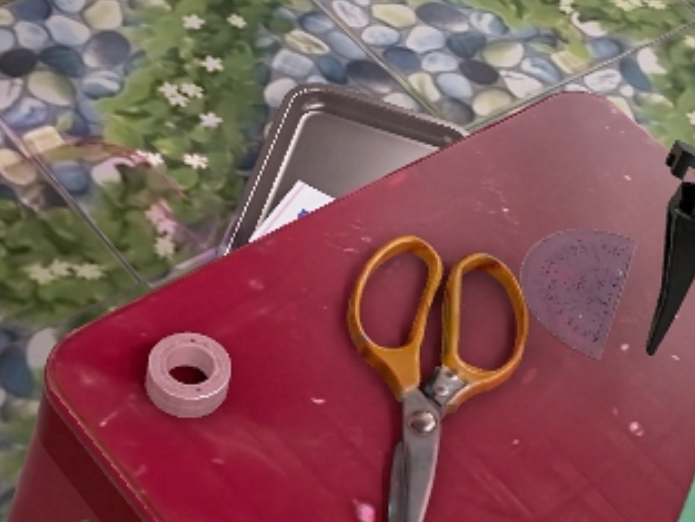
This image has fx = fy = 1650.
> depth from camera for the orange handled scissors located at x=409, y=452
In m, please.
~0.83 metres.
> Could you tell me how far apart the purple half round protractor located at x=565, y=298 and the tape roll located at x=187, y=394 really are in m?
~0.23 metres.
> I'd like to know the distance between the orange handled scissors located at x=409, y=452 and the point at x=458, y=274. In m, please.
~0.12 metres.
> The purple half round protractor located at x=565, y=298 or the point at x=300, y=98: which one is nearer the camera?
The purple half round protractor located at x=565, y=298.
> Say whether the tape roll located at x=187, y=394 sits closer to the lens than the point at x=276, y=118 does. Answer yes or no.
Yes.
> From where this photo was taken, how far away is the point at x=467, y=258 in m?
~0.92 metres.
